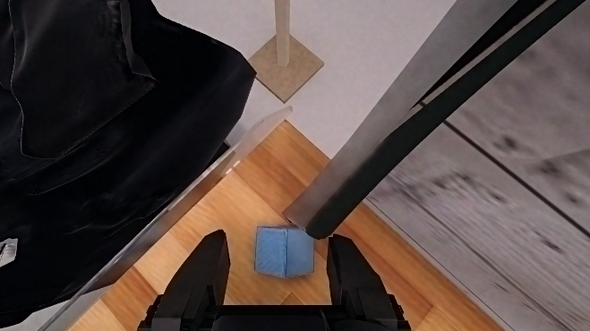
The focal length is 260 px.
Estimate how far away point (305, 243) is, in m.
0.168
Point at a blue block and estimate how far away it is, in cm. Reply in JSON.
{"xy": [292, 243], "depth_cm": 15.9}
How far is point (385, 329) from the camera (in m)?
0.082
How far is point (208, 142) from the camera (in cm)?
47.3
